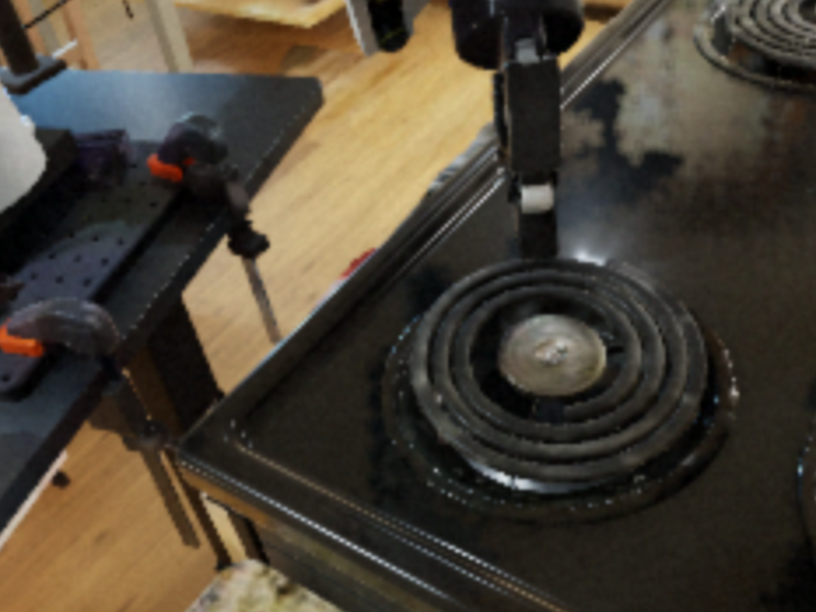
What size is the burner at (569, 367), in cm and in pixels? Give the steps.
True span ~ 14.6 cm
Endpoints: (416, 393), (703, 345)
Span in pixels = sqrt((703 - 416)**2 + (393 - 345)**2) = 291 px
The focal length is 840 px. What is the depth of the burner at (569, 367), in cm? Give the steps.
Distance = focal length * true span / span in pixels = 840 * 14.6 / 291 = 42.1 cm
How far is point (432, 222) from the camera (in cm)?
55.5
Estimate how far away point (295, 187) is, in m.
2.372
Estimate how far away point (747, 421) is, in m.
0.407
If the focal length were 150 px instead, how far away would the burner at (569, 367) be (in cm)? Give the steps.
Distance = focal length * true span / span in pixels = 150 * 14.6 / 291 = 7.5 cm
